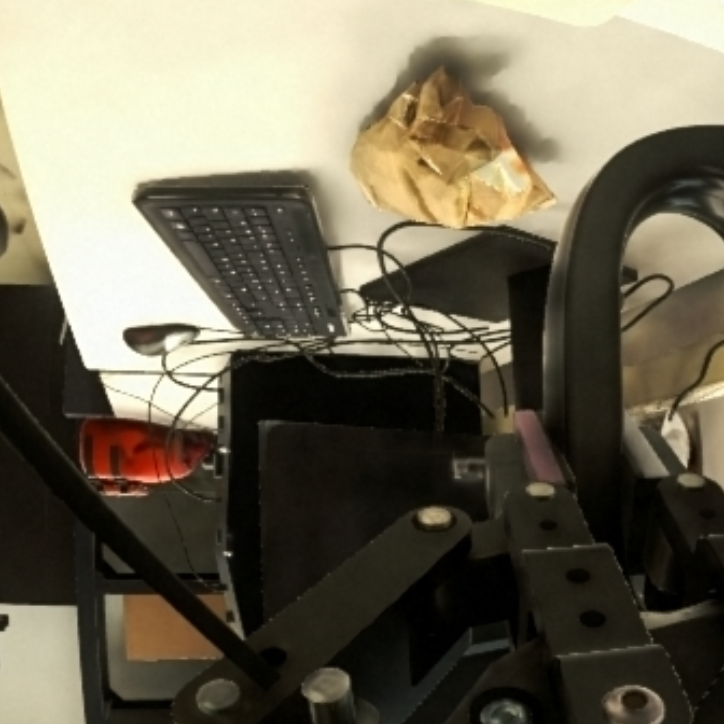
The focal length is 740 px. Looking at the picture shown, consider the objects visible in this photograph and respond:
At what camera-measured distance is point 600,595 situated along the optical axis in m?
0.083

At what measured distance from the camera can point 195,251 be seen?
69.6 centimetres

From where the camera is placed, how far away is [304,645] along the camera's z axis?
0.290ft

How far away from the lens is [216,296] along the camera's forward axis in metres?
0.852

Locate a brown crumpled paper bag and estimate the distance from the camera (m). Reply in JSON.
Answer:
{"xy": [468, 156], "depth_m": 0.418}

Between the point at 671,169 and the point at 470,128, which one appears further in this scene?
the point at 470,128

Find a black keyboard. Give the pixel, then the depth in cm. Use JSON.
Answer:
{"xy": [257, 246], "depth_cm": 67.8}

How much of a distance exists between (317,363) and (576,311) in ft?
3.419

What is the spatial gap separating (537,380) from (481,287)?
14.6 cm

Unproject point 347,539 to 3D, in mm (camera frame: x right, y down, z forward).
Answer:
(-15, 168, 685)

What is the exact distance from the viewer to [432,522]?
0.371 feet

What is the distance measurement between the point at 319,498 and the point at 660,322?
0.572 m

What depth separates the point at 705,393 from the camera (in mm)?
827

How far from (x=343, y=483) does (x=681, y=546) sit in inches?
23.77

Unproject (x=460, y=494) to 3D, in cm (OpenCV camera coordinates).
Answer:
(10.3, 14.0, 76.6)

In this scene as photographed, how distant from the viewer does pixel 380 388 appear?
4.070ft

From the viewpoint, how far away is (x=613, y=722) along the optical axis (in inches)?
2.37
